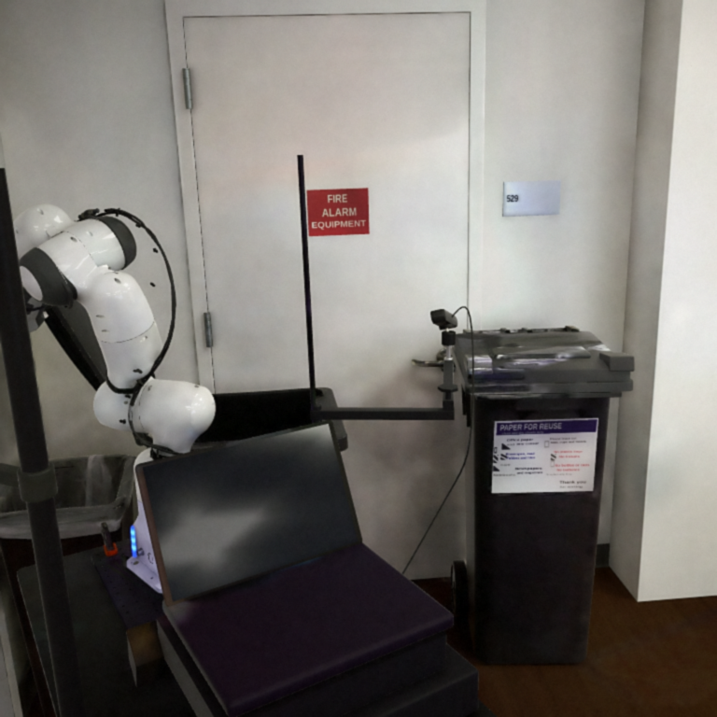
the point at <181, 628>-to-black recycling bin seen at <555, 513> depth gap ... 1.16 m
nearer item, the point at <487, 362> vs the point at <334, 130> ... The point at <487, 362>
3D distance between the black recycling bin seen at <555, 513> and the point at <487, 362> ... 0.55 m
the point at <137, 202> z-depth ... 2.51 m
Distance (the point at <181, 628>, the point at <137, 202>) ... 1.70 m
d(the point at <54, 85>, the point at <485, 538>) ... 1.96 m
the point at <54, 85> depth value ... 2.39 m
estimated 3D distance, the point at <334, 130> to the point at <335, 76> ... 0.17 m
